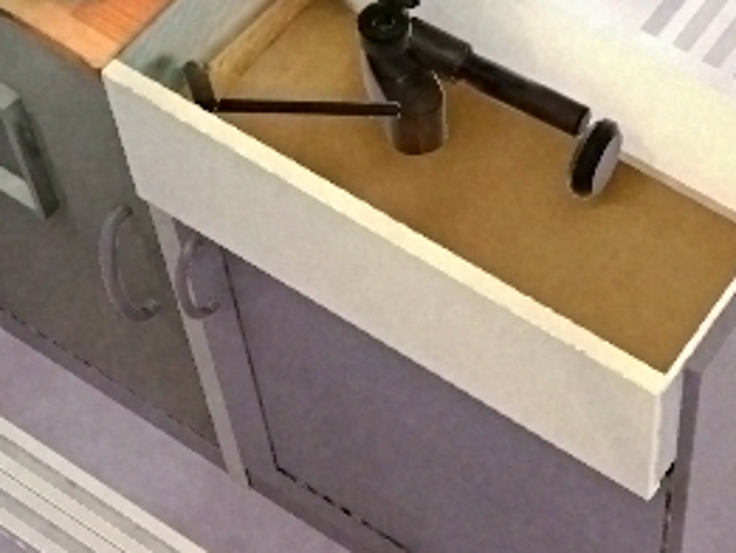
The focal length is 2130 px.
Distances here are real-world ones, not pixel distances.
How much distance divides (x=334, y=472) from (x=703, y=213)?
37.6 centimetres

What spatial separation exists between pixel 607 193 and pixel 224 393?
1.214 ft

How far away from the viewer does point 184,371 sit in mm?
1441

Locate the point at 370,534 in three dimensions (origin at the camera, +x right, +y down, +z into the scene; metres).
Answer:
(0.003, 0.173, 1.449)

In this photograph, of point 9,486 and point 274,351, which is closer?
point 9,486

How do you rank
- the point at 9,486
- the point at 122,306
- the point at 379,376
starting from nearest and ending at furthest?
the point at 9,486 < the point at 379,376 < the point at 122,306

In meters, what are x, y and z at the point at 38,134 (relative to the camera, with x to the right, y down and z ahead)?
(-0.193, -0.084, 1.276)

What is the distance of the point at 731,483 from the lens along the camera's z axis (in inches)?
46.44

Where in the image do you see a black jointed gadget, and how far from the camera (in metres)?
[387,52], 1.149 metres

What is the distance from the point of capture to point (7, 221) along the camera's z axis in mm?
1434

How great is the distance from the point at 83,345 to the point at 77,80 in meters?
0.397

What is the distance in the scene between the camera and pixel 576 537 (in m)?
1.229

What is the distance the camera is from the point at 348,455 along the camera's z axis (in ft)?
4.483

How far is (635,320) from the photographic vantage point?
3.622 ft

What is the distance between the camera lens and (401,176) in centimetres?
116.1

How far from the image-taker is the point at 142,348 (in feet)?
4.791

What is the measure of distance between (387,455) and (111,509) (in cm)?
38.0
